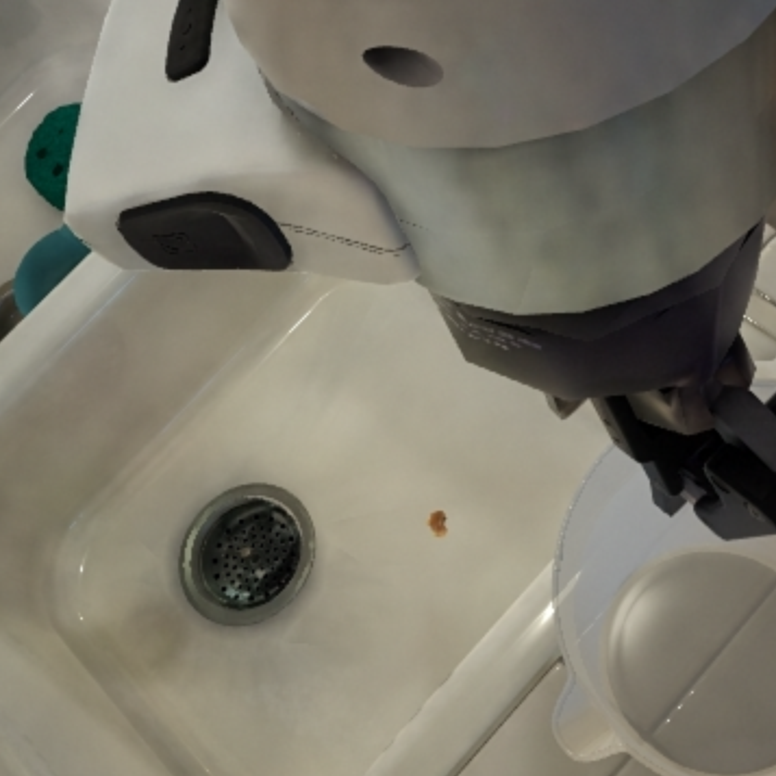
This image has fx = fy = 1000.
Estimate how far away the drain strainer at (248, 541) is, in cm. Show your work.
True size ≈ 8.4 cm
Edges: (248, 502), (248, 608)
Size in the image = 608 − 502 = 106 px
Depth = focal length × true size ÷ size in the image = 1000 × 8.4 ÷ 106 = 79.2 cm
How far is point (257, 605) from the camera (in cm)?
77.9
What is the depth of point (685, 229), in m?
0.151
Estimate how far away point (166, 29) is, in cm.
17.7
